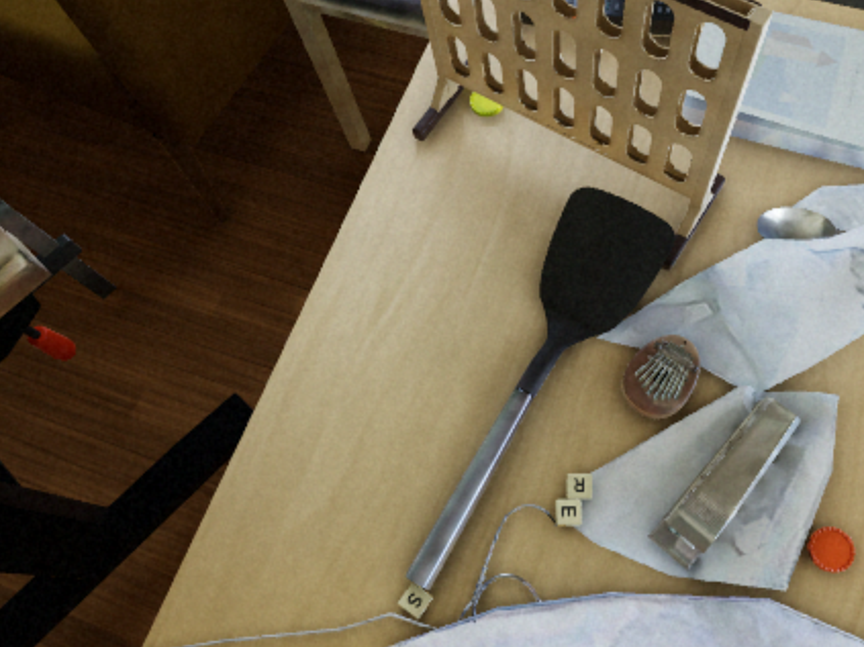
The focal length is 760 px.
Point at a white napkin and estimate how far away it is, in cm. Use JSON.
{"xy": [856, 278], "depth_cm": 56.8}
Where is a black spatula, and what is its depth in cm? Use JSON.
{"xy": [583, 296], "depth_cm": 62.4}
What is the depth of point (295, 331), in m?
0.647
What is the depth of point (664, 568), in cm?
55.9
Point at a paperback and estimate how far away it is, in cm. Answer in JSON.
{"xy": [826, 94], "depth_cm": 66.3}
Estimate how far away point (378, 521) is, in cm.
58.7
